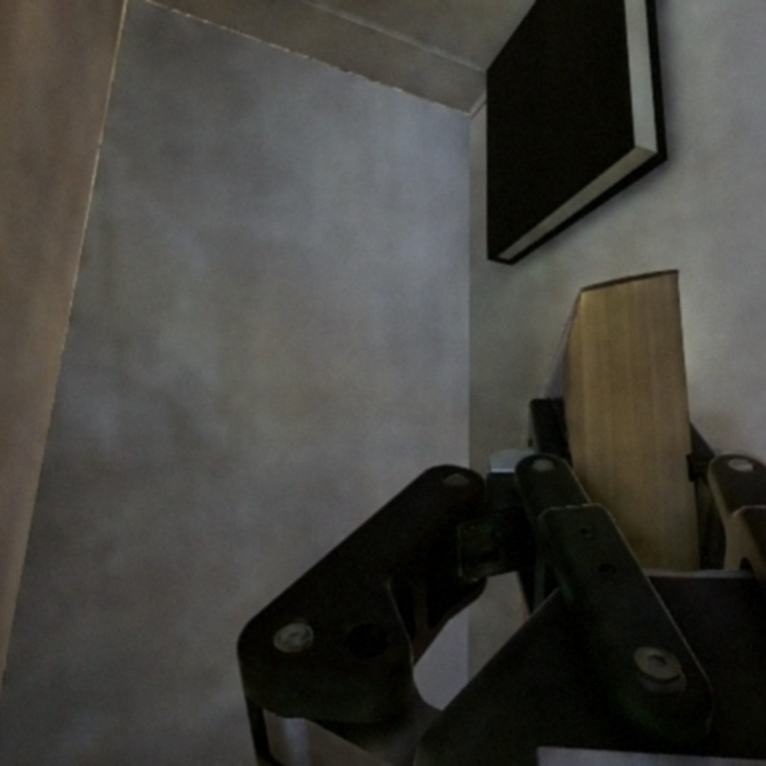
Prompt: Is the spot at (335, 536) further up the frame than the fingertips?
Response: no

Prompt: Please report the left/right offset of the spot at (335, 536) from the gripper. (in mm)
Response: left by 129

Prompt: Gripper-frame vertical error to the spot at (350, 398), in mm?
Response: down by 92

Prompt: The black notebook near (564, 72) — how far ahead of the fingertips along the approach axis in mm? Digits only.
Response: 248

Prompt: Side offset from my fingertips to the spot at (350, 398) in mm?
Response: left by 126

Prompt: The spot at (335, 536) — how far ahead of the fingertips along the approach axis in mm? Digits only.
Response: 181

